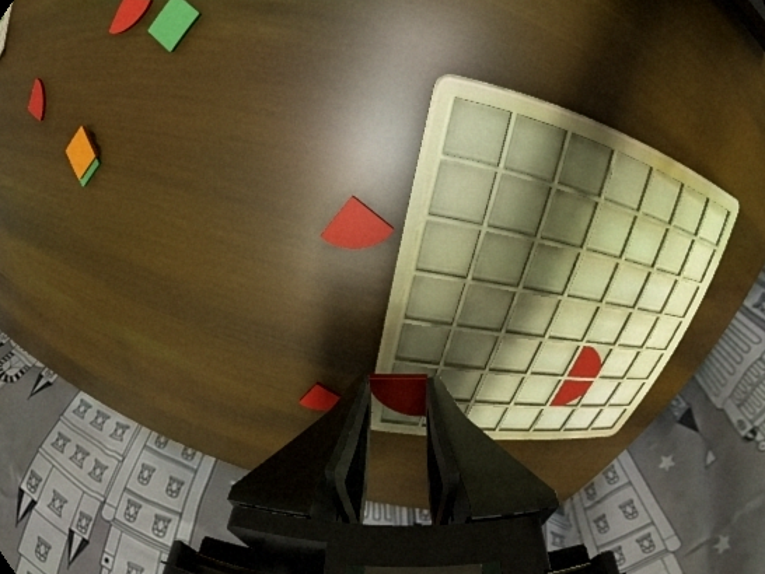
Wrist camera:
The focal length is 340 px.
Query: What left/right and up/down correction puts the white grid board at (604,270) dead ahead of the jaws? Tell me briefly.
Result: Shift 117 mm to the right and 28 mm up.
Query: Along the gripper's pointing direction, would the white grid board at (604,270) lie beyond a 66 mm advance?
Result: no
